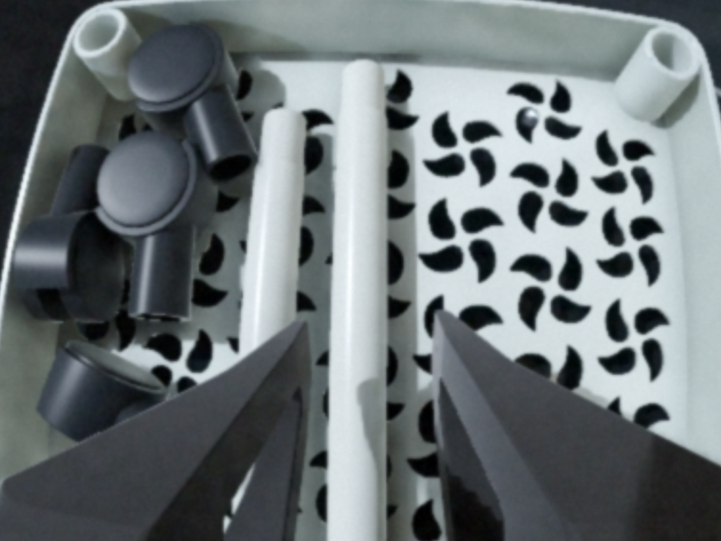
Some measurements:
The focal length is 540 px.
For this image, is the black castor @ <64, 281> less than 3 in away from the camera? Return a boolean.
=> false
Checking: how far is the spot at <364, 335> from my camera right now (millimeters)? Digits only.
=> 134
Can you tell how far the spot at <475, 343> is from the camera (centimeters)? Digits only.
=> 8.4
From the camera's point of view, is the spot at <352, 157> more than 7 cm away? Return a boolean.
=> true
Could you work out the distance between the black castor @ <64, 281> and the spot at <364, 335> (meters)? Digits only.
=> 0.078
